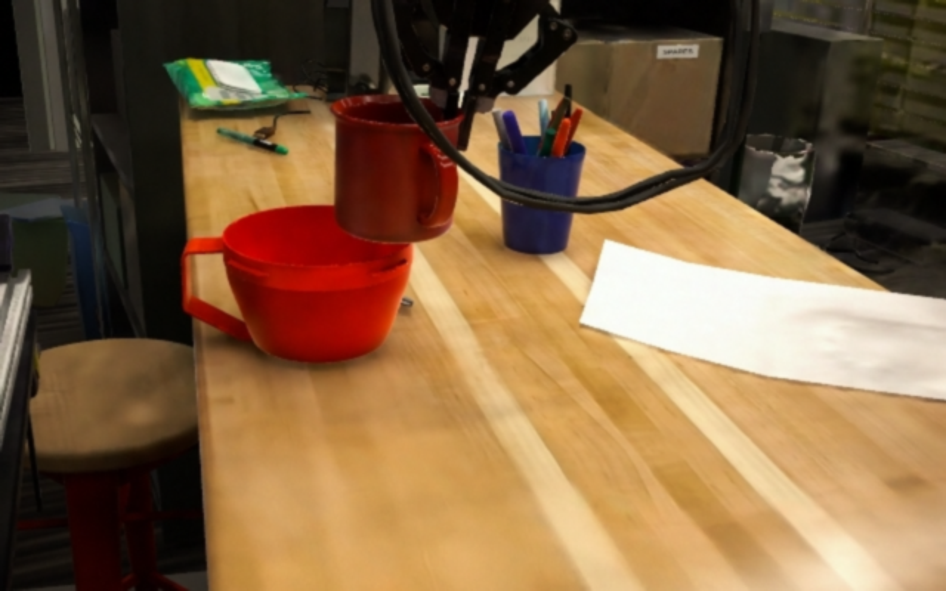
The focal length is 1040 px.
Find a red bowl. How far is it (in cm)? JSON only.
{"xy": [349, 308], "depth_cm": 70.7}
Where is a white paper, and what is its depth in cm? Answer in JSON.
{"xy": [878, 336], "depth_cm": 82.3}
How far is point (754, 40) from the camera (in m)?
0.59
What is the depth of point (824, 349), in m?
0.80
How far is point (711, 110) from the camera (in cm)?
232.6
